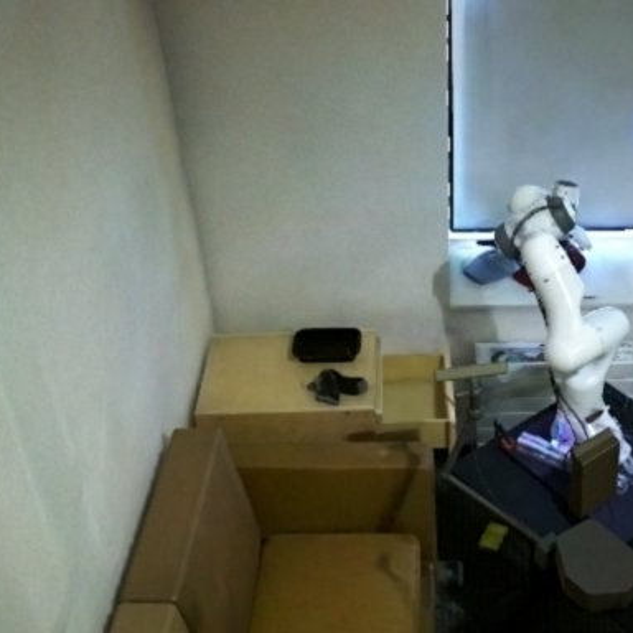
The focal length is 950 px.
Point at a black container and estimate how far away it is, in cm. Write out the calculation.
Location: (332, 351)
Edges: (291, 345), (360, 345)
Size in the image = 360 - 291 = 69 px
True size: about 22.7 cm
Depth = focal length * true size / size in the image = 950 * 22.7 / 69 = 312.5 cm
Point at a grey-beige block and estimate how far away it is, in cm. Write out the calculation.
Location: (590, 567)
Edges: (557, 536), (632, 599)
Size in the image = sqrt((632 - 557)^2 + (599 - 536)^2) = 98 px
True size: about 22.2 cm
Depth = focal length * true size / size in the image = 950 * 22.2 / 98 = 215.2 cm
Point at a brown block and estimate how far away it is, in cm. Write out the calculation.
Location: (590, 493)
Edges: (572, 472), (618, 473)
Size in the image = sqrt((618 - 572)^2 + (473 - 472)^2) = 46 px
True size: about 11.8 cm
Depth = focal length * true size / size in the image = 950 * 11.8 / 46 = 243.7 cm
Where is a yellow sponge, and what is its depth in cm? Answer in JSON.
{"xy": [498, 531], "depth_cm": 338.9}
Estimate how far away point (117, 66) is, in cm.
238.6
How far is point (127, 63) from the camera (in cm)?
246.0
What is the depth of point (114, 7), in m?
2.366
